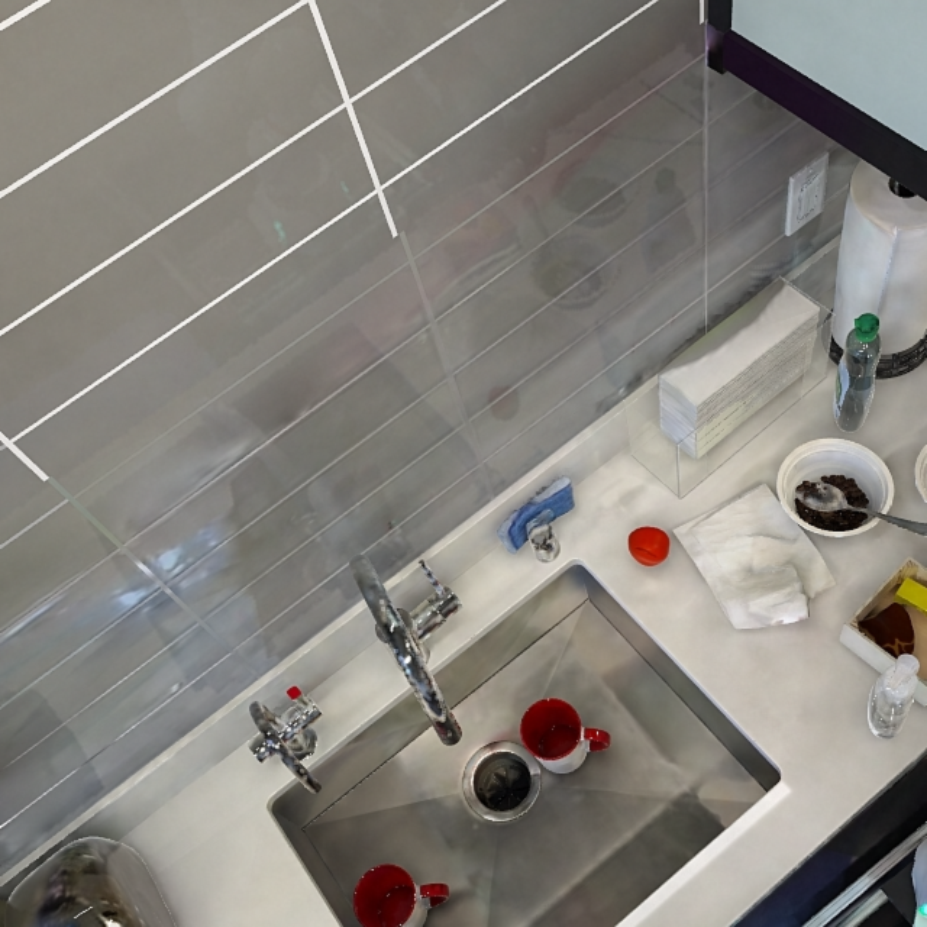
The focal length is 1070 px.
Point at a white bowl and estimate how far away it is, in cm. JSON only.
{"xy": [801, 470], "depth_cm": 154.5}
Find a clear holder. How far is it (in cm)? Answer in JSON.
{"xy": [645, 413], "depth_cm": 157.5}
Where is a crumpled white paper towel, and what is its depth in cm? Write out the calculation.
Pixel: (772, 571)
Edge pixels: (712, 591), (804, 533)
Span in pixels = √((804 − 712)² + (591 − 533)²) = 109 px
True span ≈ 15.7 cm
Distance from the camera = focal length × true span / span in pixels = 1070 × 15.7 / 109 = 154.1 cm
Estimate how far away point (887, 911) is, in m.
1.30
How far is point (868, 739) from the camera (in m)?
1.36
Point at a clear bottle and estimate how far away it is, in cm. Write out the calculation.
Pixel: (881, 707)
Edge pixels: (869, 700), (906, 718)
Span in pixels = √((906 − 869)² + (718 − 700)²) = 41 px
True span ≈ 5.2 cm
Distance from the camera = focal length × true span / span in pixels = 1070 × 5.2 / 41 = 135.7 cm
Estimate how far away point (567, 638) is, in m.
1.69
